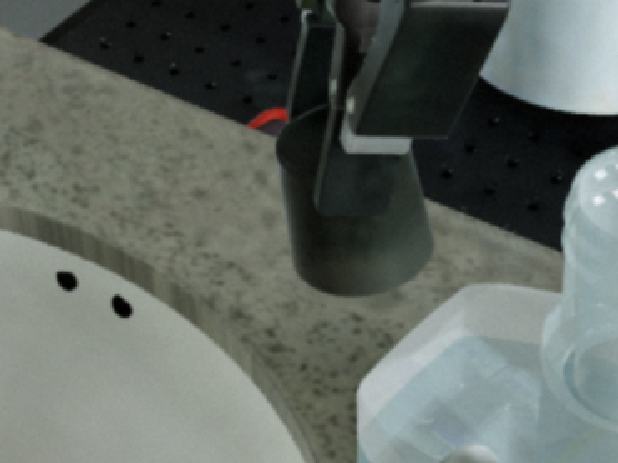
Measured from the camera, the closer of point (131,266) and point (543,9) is point (131,266).
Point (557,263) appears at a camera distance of 73 cm.
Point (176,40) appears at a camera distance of 103 cm.
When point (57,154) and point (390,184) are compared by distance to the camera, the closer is point (390,184).
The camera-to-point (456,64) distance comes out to 44 cm.
